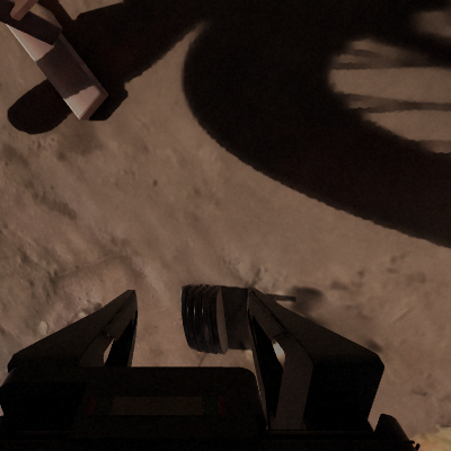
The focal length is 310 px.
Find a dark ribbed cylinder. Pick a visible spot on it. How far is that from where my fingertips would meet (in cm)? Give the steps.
Where the fingertips would meet: at (193, 302), depth ≈ 16.9 cm
Dark ribbed cylinder: at (199, 316), depth ≈ 29.4 cm
Ahead = object depth - fingertip depth = 29.4 - 16.9 = 12.5 cm
Right of the fingertips ≈ 0.7 cm
Down from the fingertips ≈ 4.4 cm
Straight-line distance = sqrt(ahead^2 + right^2 + down^2) = sqrt(12.5^2 + 0.7^2 + 4.4^2) = 13.3 cm
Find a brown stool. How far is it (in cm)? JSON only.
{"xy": [46, 52], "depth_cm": 30.4}
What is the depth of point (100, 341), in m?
0.109
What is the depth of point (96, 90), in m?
0.297
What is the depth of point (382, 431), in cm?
7.5
